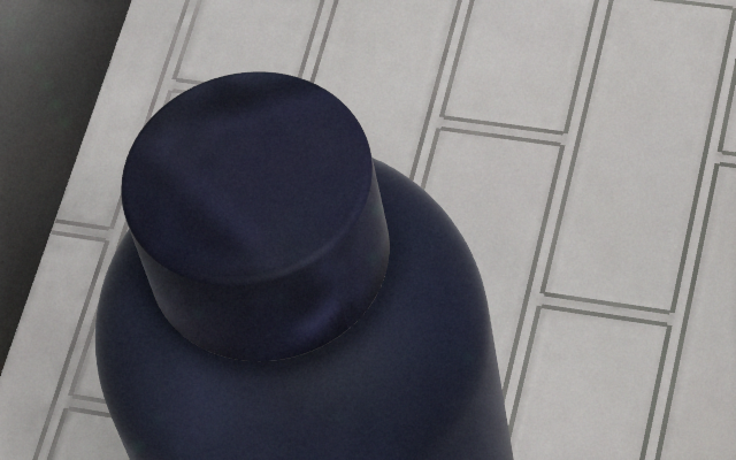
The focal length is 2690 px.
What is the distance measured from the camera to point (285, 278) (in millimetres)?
437

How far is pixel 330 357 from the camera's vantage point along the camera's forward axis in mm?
461

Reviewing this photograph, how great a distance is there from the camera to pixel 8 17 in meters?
0.851

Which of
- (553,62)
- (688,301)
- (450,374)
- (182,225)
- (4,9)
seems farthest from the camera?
(4,9)

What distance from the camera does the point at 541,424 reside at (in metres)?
0.663

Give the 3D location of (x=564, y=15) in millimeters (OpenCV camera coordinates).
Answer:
(53, -58, 727)

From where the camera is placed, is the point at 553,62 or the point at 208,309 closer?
the point at 208,309

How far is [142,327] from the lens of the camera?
0.470 metres

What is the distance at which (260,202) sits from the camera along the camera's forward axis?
444 millimetres

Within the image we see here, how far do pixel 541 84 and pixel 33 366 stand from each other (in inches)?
6.04

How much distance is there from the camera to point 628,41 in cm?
72.0

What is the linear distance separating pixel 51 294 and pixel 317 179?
0.876 feet

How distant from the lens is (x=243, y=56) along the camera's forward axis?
733 mm

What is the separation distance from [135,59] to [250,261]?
1.006 feet

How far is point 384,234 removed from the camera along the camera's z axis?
46.0cm

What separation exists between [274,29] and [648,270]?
0.129m

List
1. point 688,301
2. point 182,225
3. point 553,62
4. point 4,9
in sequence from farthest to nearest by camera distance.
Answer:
point 4,9, point 553,62, point 688,301, point 182,225

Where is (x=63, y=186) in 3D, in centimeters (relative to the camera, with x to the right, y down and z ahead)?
(-10.6, -1.5, 93.2)

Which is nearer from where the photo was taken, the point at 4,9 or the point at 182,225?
the point at 182,225

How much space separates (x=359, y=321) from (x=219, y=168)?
0.038m

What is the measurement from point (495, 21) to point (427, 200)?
9.83 inches

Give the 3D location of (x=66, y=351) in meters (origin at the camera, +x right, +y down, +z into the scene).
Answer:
(-0.078, 0.031, 0.690)

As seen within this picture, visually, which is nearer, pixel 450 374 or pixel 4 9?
pixel 450 374
